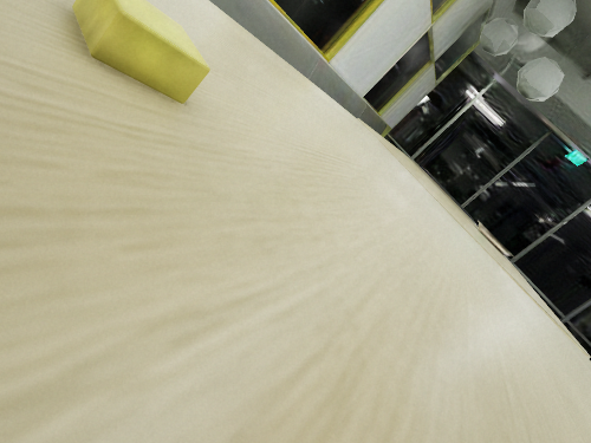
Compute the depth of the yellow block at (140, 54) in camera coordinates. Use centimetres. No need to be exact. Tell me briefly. 11cm, roughly.
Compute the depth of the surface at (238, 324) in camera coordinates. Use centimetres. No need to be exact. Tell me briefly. 7cm, roughly.
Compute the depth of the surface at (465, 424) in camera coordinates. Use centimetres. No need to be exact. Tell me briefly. 12cm, roughly.
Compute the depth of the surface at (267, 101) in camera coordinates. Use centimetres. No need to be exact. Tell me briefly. 25cm, roughly.
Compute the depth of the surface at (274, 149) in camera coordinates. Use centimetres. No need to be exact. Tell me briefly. 18cm, roughly.
